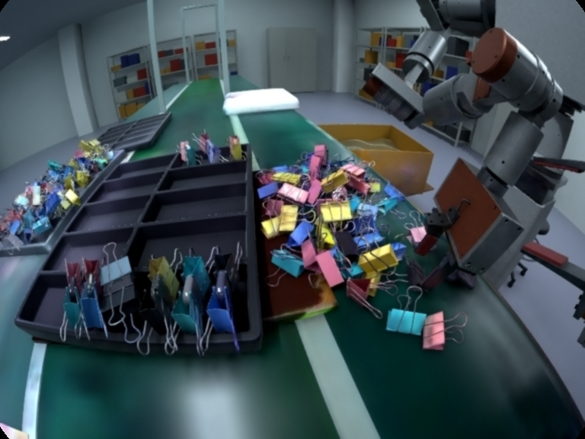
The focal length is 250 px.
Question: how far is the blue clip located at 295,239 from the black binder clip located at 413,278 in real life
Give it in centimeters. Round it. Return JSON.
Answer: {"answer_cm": 20}

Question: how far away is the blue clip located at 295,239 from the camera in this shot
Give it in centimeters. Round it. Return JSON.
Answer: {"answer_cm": 40}

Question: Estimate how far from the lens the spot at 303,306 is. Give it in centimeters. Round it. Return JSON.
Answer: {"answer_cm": 33}

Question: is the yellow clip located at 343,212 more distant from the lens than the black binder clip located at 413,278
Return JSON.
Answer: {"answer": true}

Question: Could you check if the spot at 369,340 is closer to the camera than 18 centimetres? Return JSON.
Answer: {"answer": false}

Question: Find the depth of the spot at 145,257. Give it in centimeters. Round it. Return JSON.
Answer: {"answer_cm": 38}

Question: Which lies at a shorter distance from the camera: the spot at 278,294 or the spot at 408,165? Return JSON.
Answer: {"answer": "spot at 278,294"}

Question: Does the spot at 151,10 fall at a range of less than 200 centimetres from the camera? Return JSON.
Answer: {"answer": true}

